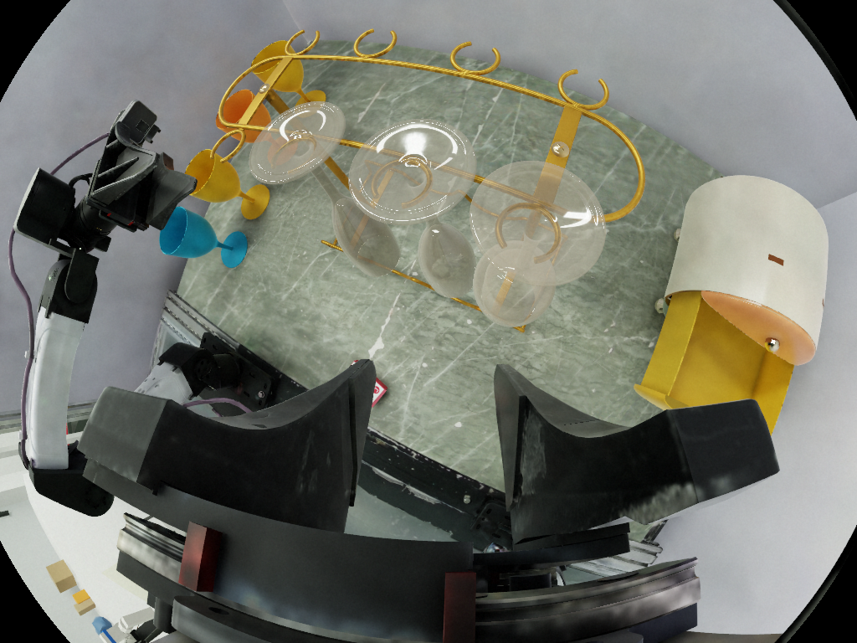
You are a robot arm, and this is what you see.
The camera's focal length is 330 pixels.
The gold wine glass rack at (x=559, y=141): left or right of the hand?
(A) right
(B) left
(A) right
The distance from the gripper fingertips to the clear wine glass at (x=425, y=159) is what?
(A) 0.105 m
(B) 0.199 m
(A) 0.105 m
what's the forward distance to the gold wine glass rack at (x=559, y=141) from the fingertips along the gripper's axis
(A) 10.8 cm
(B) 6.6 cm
(A) 10.8 cm
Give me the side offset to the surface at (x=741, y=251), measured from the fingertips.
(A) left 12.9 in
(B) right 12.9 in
(B) right 12.9 in
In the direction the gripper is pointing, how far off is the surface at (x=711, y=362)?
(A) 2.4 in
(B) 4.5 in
(B) 4.5 in
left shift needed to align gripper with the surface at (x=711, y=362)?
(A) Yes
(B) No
(B) No
